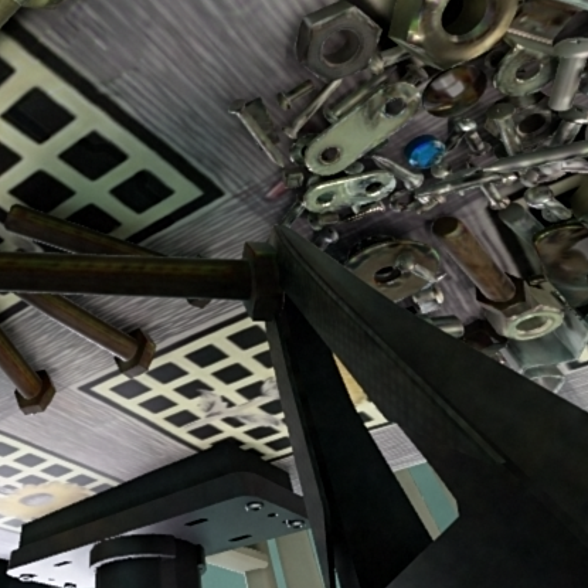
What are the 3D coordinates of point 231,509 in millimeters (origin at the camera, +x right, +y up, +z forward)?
(-42, -103, 269)

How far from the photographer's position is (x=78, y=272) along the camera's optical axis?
86 mm

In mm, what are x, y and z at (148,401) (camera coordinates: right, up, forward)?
(-75, -51, 225)

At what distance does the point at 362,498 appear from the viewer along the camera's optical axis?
95mm

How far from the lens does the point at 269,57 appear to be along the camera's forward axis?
9.9 cm

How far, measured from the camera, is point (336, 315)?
0.254 feet

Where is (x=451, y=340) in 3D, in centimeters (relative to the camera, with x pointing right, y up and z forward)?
(1.8, -0.4, 7.3)

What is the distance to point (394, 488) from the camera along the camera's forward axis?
0.320 ft

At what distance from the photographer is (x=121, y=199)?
0.399 feet

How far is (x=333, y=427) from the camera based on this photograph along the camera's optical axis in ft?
0.320

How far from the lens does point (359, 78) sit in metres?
0.113

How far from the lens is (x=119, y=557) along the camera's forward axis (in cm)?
27.6
